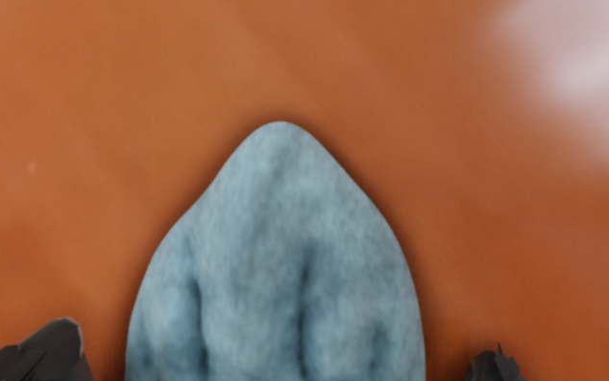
(1) What's the camera's distance to the point at (176,321)?
Solution: ~7.3 cm
(2) What's the camera's distance to the point at (401,212)?
Solution: ~9.5 cm
(3) What's the camera's distance to the point at (419,87)?
Solution: ~9.5 cm
(4) What's the camera's distance to the point at (92,112)?
Solution: ~9.5 cm
(5) What's the camera's distance to the point at (173,125)?
Solution: ~9.5 cm
